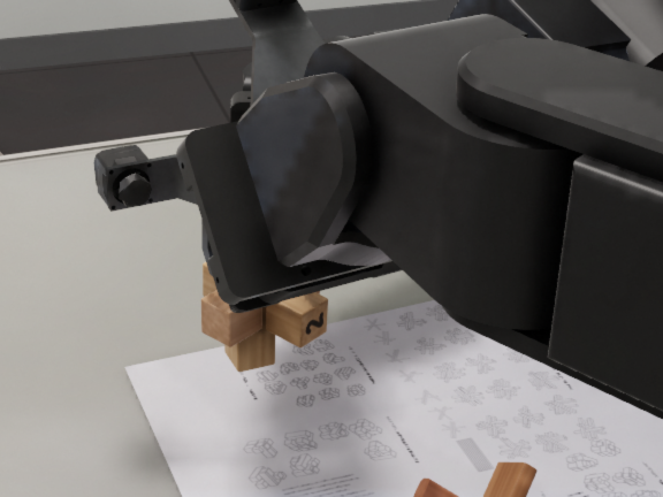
**Which of the spot at (640,79) and the spot at (162,166) is the camera farther from?**
the spot at (162,166)

**From the camera, how far is the spot at (457,429)? Round it. Don't use digits.**
eighty centimetres

**Camera distance of the spot at (639,438)? Round it. Don't use digits.**
eighty centimetres

